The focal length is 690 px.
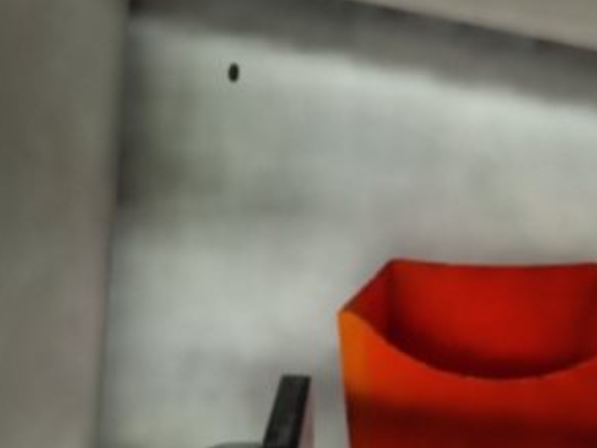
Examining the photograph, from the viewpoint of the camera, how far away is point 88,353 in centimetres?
18.5

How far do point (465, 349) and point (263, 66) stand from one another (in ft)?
0.301

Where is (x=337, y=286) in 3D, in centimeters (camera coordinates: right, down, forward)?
(1.2, 1.7, 18.8)

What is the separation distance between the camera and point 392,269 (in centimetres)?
18.2

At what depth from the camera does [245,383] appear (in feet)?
0.648

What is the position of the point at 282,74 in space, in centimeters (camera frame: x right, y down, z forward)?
(-0.3, -3.6, 17.8)

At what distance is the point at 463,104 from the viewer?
175mm

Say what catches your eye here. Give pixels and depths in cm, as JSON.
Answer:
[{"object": "red fry box", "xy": [426, 351], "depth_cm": 18.7}]

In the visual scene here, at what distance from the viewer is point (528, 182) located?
0.177 m

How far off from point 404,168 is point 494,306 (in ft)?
0.148

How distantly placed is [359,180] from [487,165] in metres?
0.034

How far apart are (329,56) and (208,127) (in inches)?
1.39

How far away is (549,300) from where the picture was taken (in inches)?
7.10

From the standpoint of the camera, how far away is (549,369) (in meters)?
0.185

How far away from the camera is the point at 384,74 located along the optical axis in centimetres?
17.5
